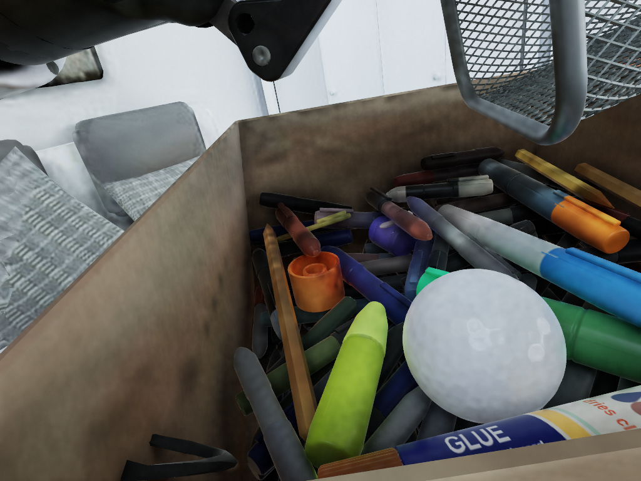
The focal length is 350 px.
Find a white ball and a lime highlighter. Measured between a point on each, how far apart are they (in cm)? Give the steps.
White ball: pixel (494, 320), depth ≈ 8.5 cm
Lime highlighter: pixel (365, 349), depth ≈ 11.3 cm
Difference in the image plane ≈ 3.1 cm
Depth difference = 11.3 - 8.5 = 2.8 cm
Straight-line distance = sqrt(difference in the image plane^2 + depth difference^2) = sqrt(3.1^2 + 2.8^2) = 4.2 cm
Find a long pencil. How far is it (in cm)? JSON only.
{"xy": [300, 387], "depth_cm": 11.2}
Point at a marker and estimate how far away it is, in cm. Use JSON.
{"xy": [611, 282], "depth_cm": 10.3}
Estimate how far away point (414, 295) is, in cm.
15.6
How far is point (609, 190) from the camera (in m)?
0.178
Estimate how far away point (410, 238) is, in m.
0.196
